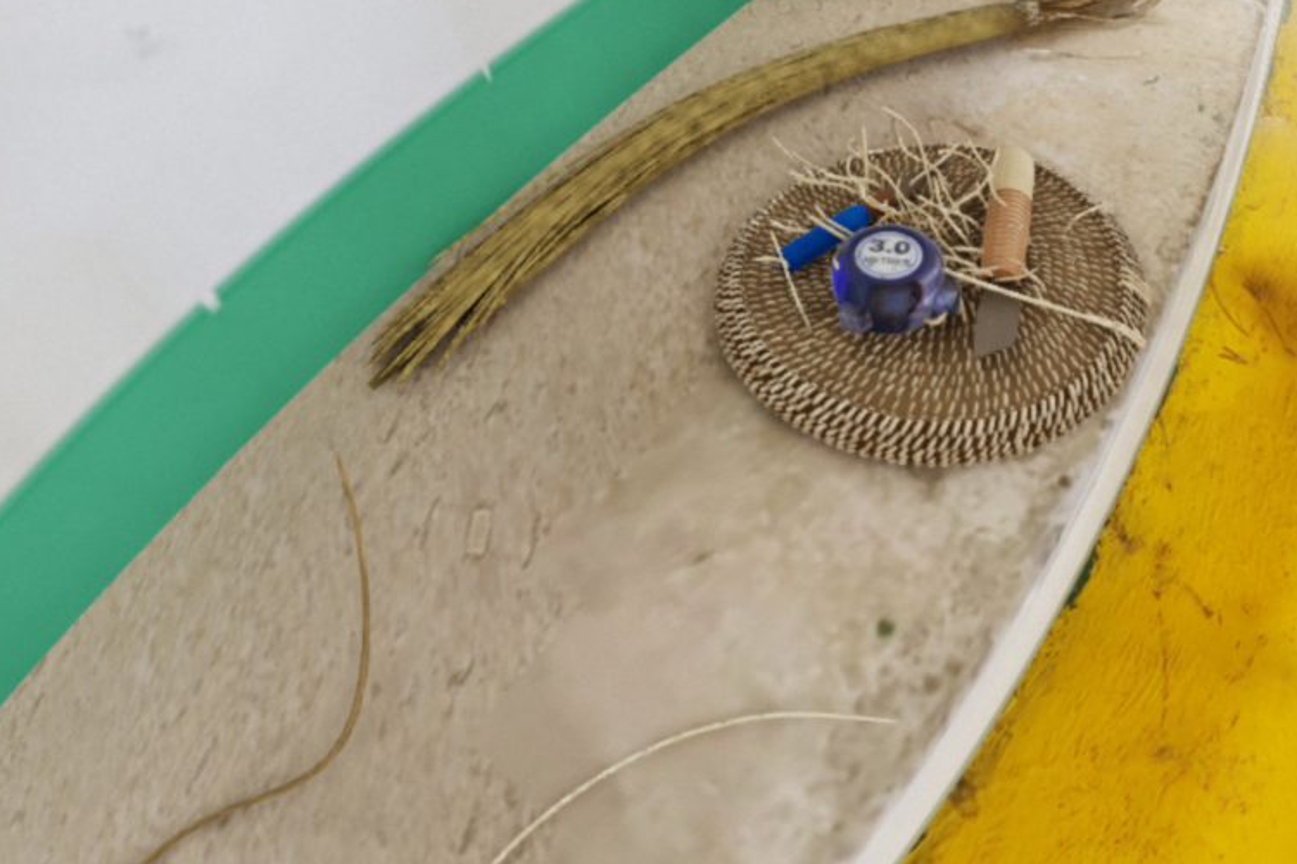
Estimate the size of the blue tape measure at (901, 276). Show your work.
Physical size ≈ 5.9 cm
Opposite edges: (832, 291), (948, 266)
Size in pixels = sqrt((948 - 832)^2 + (291 - 266)^2) = 119 px
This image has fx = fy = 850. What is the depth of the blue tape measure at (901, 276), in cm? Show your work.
Depth = focal length * physical size / size in pixels = 850 * 5.9 / 119 = 42.1 cm
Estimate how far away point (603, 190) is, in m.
0.554
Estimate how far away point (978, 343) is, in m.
0.377
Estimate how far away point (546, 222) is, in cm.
54.3
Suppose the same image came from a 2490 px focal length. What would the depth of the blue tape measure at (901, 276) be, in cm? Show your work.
Depth = focal length * physical size / size in pixels = 2490 * 5.9 / 119 = 123.5 cm
